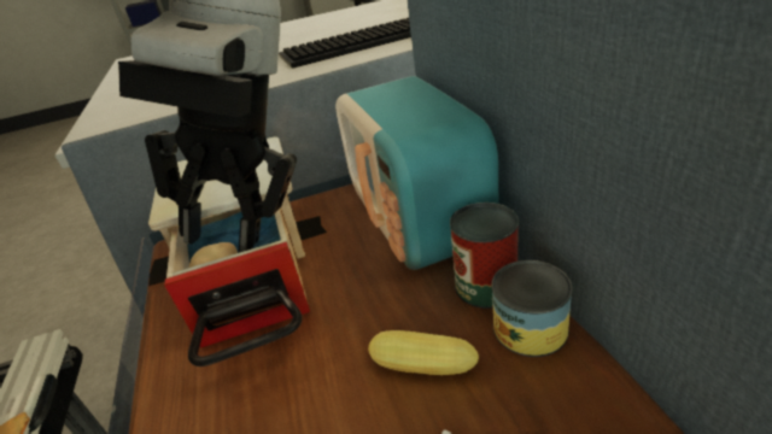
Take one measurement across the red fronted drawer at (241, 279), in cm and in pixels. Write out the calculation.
Actual size ≈ 11.4 cm
Edges: (173, 301), (296, 263)
Size in pixels = √((296 − 173)² + (301 − 263)²) = 129 px
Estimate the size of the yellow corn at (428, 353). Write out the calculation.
Actual size ≈ 9.1 cm
Edges: (369, 347), (478, 358)
Size in pixels = √((478 − 369)² + (358 − 347)²) = 110 px
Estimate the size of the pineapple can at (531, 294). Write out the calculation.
Actual size ≈ 8.2 cm
Edges: (531, 260), (531, 356)
Size in pixels = 356 − 260 = 96 px
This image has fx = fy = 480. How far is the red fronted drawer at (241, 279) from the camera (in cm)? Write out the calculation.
Depth = focal length × actual size ÷ size in pixels = 480 × 11.4 ÷ 129 = 42.4 cm
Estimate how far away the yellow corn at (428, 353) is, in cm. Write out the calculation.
Depth = focal length × actual size ÷ size in pixels = 480 × 9.1 ÷ 110 = 39.7 cm
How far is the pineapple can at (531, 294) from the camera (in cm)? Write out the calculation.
Depth = focal length × actual size ÷ size in pixels = 480 × 8.2 ÷ 96 = 41.0 cm
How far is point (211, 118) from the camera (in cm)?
39.2
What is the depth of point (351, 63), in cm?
100.9
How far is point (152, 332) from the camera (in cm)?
49.7
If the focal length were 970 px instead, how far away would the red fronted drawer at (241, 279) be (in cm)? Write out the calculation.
Depth = focal length × actual size ÷ size in pixels = 970 × 11.4 ÷ 129 = 85.7 cm
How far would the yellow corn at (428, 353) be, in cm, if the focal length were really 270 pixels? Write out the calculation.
Depth = focal length × actual size ÷ size in pixels = 270 × 9.1 ÷ 110 = 22.3 cm
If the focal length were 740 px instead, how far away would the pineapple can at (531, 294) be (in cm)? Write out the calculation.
Depth = focal length × actual size ÷ size in pixels = 740 × 8.2 ÷ 96 = 63.2 cm
